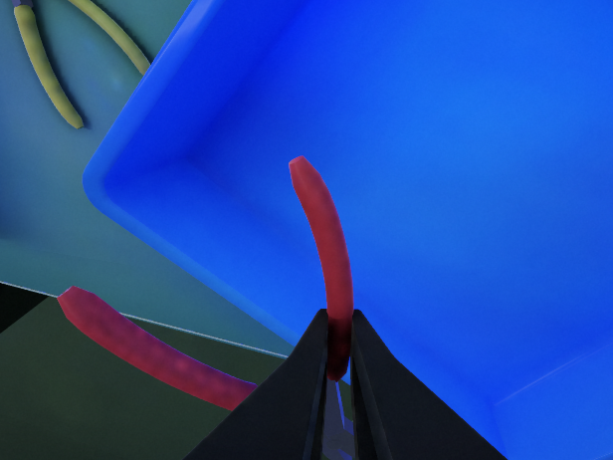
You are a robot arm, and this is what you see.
Estimate the camera's range to the point at [289, 290]. Answer in meters. Tell me briefly. Answer: 0.245 m or so.
Checking: how far is the point at [130, 153] from the point at [256, 6]? Answer in meters. Tell me briefly. Answer: ~0.103 m
Looking at this photo, is the point at [256, 6] farther from the camera than the point at [155, 165]? Answer yes or no. Answer: no
The point at [569, 303] is less than 0.5 m from camera, true? Answer yes or no. Answer: yes
Calculate the distance from the point at [356, 310] to the point at [155, 165]. Answer in meters. Answer in a sentence. Answer: I get 0.178 m.
0.059 m: is the point at [356, 310] farther than that from the camera? Answer yes or no. Answer: yes
Does the point at [49, 76] appear closer to the camera than the point at [130, 153] in this picture? Answer yes or no. Answer: no
The point at [49, 76] is how far from the point at [289, 290]? Answer in meters. Tell me briefly. Answer: Straight line: 0.226 m.
